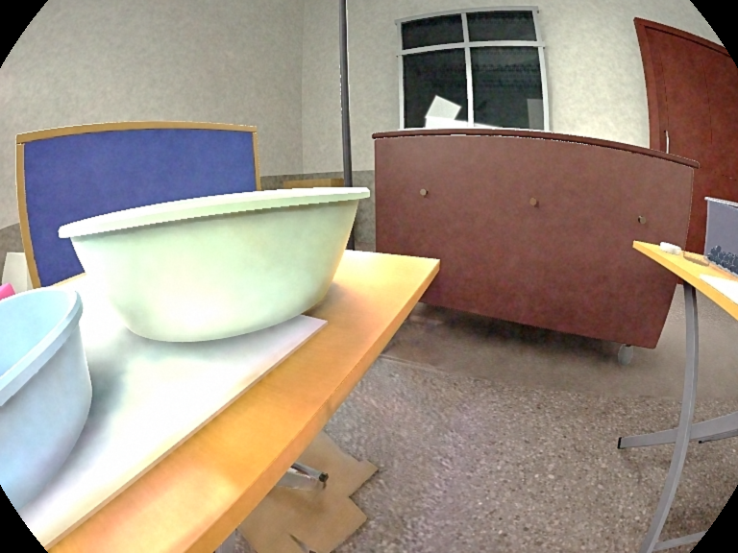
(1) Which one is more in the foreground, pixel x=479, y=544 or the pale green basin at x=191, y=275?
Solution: pale green basin at x=191, y=275
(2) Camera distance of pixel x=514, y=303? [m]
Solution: 0.910
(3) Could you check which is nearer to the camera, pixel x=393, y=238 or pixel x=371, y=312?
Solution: pixel x=371, y=312
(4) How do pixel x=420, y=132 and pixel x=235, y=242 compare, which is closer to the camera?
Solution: pixel x=235, y=242
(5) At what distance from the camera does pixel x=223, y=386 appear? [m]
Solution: 0.147
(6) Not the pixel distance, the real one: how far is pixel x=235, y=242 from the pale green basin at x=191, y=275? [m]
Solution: 0.035
